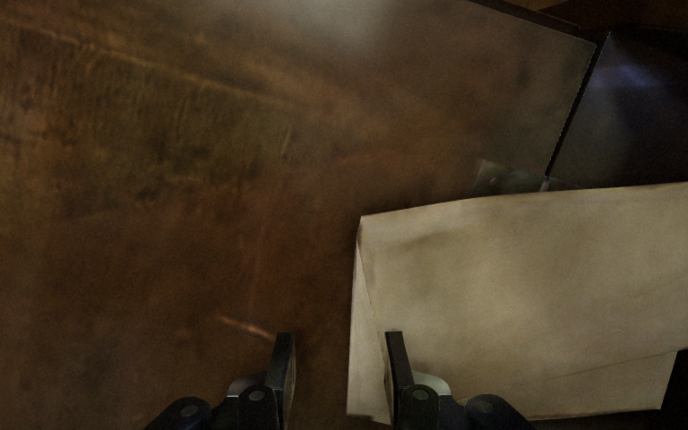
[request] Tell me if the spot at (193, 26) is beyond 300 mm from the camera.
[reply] No
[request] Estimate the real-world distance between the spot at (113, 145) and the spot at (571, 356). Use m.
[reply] They're about 0.232 m apart.
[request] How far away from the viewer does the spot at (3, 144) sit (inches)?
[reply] I'd estimate 7.4 in.
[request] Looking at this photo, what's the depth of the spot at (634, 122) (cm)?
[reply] Roughly 18.8 cm.
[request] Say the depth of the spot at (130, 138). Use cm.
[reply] I'd say 18.6 cm.
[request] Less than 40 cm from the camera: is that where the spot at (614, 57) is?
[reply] Yes
